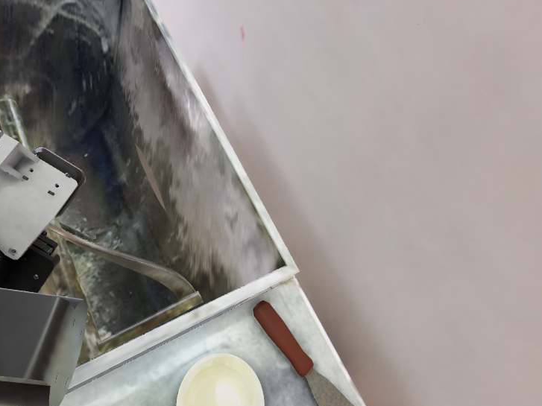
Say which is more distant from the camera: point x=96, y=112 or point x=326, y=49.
point x=96, y=112
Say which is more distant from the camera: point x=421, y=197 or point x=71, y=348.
point x=421, y=197
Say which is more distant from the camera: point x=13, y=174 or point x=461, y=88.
point x=461, y=88
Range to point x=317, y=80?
426 mm
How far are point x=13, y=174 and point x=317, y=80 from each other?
318 mm
